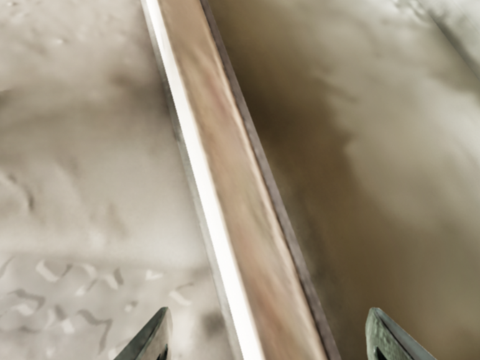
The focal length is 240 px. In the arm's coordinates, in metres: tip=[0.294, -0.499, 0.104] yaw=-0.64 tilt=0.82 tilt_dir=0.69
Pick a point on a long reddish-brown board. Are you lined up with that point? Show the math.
Long reddish-brown board: at (268, 295)
Going straight down, the gripper lands at: (249, 309)
Offset right in the picture ≈ 0.010 m
Offset up in the picture ≈ 0.006 m
Picture right, in the arm's axes = (cos(yaw), sin(yaw)) = (cos(-0.64), sin(-0.64)) = (0.802, -0.597)
Picture up, in the arm's axes = (-sin(yaw), cos(yaw)) = (0.597, 0.802)
Move = offset right × picture right + offset up × picture up = 0.010 × (0.802, -0.597) + 0.006 × (0.597, 0.802) = (0.012, -0.001) m
Goal = tip + move = (0.294, -0.499) + (0.012, -0.001) = (0.306, -0.500) m
Distance to move = √(0.012² + (-0.001)²) = 0.012 m
Lined up (within 0.02 m)? 0.012 < 0.02, so yes
